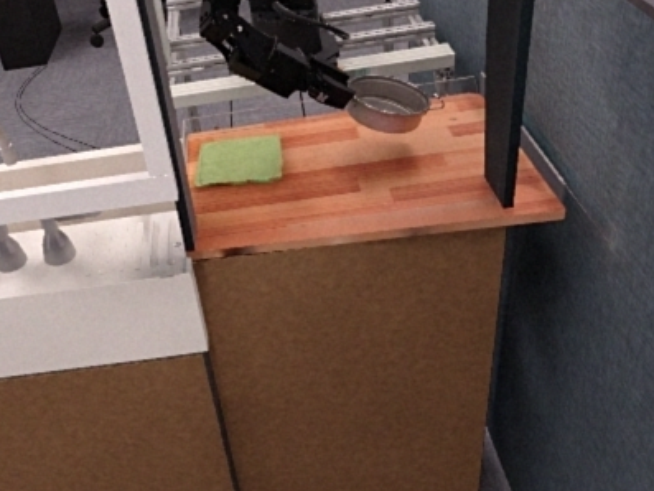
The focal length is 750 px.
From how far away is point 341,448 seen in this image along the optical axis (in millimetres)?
1033

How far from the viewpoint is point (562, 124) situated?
2.988 feet

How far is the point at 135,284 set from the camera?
2.568 ft

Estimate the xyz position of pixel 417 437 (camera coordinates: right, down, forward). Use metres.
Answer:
(0.121, 0.263, 1.037)

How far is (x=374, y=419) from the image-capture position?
100.3 cm

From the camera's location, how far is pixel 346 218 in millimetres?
833

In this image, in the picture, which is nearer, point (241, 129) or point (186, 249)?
point (186, 249)

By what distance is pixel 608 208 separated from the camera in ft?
2.697

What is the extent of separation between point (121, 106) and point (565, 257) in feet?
6.800

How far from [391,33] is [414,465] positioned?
66.2cm

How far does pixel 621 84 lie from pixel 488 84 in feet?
0.400

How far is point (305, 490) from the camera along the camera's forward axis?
1.080 m

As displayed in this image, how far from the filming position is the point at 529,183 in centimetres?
86.2

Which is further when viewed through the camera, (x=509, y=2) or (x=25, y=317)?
(x=25, y=317)

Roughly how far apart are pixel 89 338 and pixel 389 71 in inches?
23.45

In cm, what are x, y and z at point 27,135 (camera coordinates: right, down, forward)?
(-106.2, -39.0, 254.1)

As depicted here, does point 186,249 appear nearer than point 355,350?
Yes
